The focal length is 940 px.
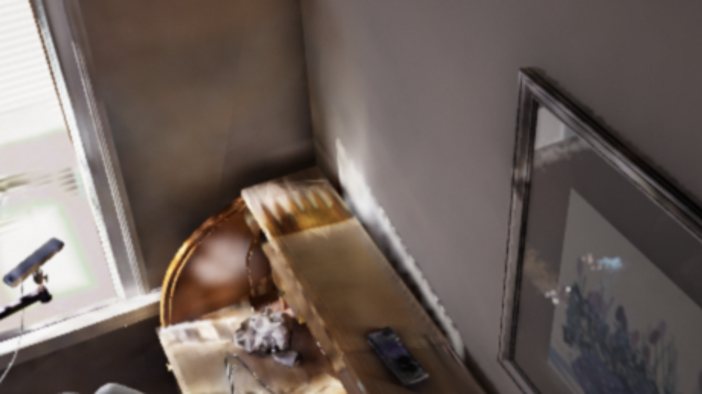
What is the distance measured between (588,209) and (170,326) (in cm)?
168.9

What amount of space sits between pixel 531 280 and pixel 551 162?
0.958 ft

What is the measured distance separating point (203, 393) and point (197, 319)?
0.289 metres

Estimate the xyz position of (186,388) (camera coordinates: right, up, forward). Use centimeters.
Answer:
(-46.7, -54.5, 267.3)

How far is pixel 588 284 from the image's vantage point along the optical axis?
157.5cm

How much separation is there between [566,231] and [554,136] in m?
0.168

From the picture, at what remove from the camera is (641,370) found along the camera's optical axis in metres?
1.505

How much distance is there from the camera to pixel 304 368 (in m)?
2.707

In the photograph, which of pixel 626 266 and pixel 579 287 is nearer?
pixel 626 266

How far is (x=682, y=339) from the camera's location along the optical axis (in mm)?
1375

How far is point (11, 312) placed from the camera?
7.649 ft

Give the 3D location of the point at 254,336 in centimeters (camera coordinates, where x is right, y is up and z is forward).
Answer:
(-28.0, -40.3, 271.6)

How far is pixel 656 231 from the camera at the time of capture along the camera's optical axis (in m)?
1.352

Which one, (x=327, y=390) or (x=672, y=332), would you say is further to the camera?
(x=327, y=390)

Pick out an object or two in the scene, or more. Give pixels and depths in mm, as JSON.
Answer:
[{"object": "crumpled bag", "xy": [261, 335], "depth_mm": 2710}, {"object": "dark rectangular slab", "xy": [392, 350], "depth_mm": 2168}]

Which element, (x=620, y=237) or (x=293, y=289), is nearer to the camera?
(x=620, y=237)

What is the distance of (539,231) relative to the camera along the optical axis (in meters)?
1.676

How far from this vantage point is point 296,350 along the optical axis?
276.2 centimetres
